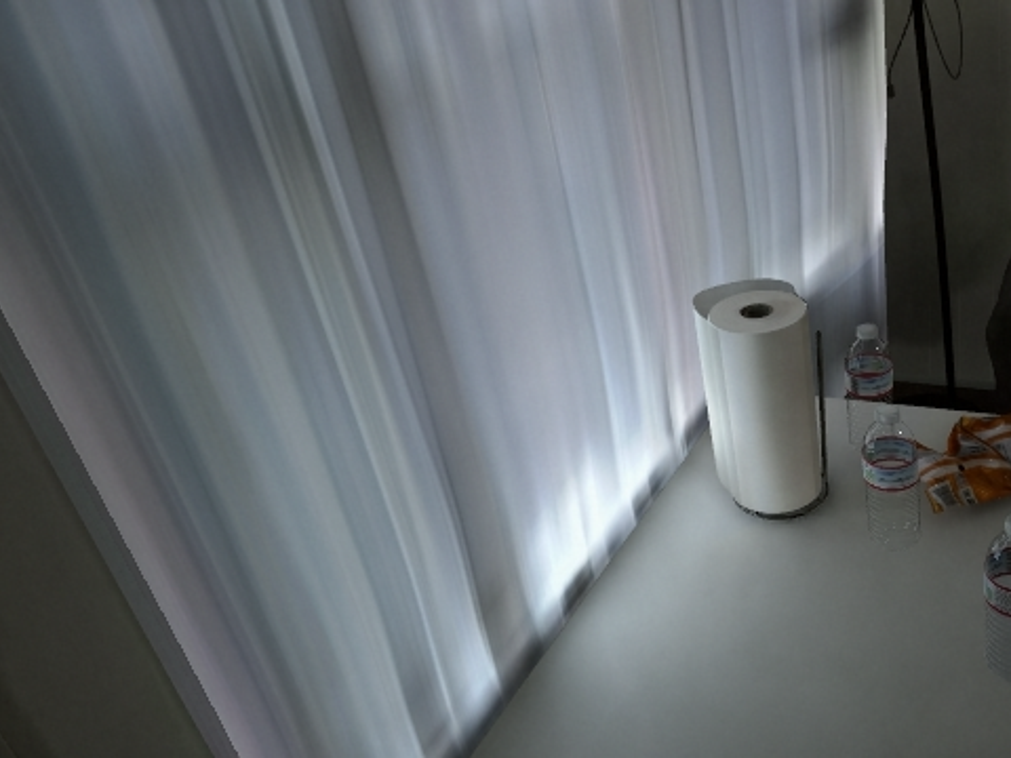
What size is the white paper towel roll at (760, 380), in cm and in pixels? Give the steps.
True size ≈ 31.7 cm
Opposite edges: (746, 280), (779, 513)
Apparent size = √((779 - 746)² + (513 - 280)²) = 235 px
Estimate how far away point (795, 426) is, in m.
1.190
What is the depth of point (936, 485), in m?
1.192
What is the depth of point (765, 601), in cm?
113.3
